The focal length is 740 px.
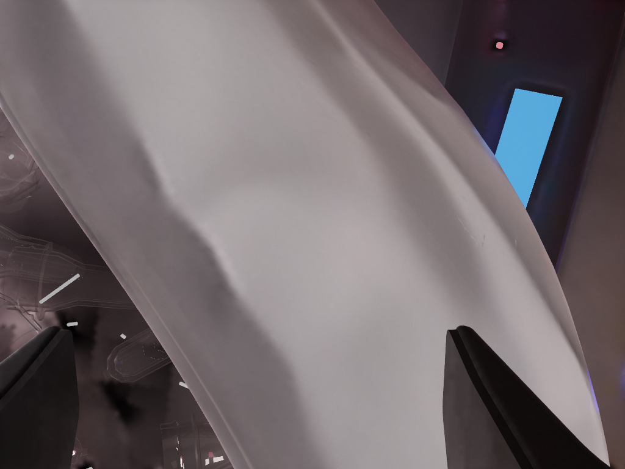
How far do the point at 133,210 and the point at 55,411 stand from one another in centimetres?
6.0

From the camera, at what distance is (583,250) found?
1.338 feet

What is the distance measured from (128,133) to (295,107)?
0.04 metres

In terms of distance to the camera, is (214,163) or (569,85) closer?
(214,163)

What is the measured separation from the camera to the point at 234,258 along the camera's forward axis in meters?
0.14

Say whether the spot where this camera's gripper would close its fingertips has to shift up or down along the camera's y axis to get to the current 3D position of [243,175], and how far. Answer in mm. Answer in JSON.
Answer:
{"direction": "up", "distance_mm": 28}

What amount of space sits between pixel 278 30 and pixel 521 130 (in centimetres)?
25.6

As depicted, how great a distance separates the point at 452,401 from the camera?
0.08 m

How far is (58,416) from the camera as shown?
8.3cm

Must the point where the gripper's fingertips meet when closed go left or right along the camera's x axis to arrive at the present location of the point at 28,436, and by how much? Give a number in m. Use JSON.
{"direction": "left", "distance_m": 0.022}

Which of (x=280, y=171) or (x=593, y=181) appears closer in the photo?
(x=280, y=171)

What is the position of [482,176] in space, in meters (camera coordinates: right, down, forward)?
(0.045, -0.015, 0.194)

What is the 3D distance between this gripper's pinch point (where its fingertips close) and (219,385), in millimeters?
52

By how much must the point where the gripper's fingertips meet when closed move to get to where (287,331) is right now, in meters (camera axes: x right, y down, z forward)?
(0.001, 0.002, 0.054)

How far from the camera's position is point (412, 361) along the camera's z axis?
0.497 ft

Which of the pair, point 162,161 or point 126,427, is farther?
point 126,427

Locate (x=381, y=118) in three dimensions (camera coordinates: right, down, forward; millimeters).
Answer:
(17, -28, 179)

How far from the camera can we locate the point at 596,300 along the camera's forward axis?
0.41 metres

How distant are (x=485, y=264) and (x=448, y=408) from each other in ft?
0.30

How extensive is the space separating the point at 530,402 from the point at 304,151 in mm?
95

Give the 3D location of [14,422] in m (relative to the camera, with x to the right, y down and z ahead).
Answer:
(-0.029, 0.018, 0.072)

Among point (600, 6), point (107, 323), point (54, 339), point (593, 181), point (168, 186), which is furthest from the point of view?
point (593, 181)

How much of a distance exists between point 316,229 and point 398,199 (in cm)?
2.5

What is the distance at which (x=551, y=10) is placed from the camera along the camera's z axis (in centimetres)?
37.9

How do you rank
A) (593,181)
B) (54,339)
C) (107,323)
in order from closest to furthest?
(54,339), (107,323), (593,181)

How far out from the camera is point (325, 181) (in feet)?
0.51

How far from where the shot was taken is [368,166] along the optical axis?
165mm
